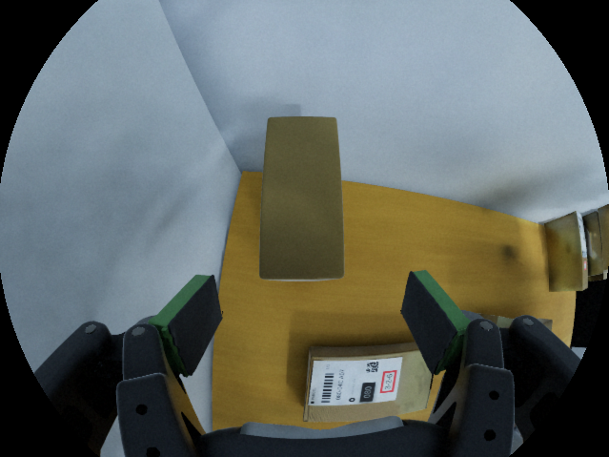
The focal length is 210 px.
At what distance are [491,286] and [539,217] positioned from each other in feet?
0.96

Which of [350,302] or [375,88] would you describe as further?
[350,302]

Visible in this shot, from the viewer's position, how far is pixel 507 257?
0.32 meters

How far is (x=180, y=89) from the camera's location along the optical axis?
152 millimetres

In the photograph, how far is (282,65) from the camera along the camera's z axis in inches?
6.10

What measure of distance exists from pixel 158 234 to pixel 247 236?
0.17 meters

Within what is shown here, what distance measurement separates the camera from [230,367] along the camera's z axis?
0.28m

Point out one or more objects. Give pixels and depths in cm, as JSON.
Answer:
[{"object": "brown flat box", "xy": [344, 381], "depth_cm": 23.5}]

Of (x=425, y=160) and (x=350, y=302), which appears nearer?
(x=425, y=160)

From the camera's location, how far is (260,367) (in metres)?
0.28

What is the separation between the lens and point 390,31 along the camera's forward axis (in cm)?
10.4

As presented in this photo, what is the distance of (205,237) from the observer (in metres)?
0.27

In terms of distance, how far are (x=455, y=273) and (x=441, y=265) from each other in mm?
36

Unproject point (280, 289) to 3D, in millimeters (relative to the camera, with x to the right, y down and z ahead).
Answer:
(-36, 93, 313)

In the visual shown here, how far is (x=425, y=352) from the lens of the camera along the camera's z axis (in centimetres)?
6.1

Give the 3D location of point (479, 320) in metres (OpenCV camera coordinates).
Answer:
(0.054, 0.028, 0.045)

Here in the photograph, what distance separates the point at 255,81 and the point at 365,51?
0.11 metres
